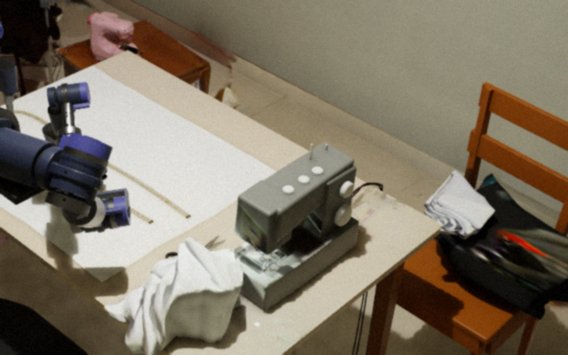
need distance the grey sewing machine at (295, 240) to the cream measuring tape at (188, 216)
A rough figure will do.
roughly 0.4 meters
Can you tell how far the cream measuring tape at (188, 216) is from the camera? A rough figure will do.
roughly 2.8 meters
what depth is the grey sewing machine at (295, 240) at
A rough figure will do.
roughly 2.6 meters
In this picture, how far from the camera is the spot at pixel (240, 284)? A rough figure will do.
roughly 2.4 meters
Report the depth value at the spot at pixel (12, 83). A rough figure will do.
roughly 2.9 meters
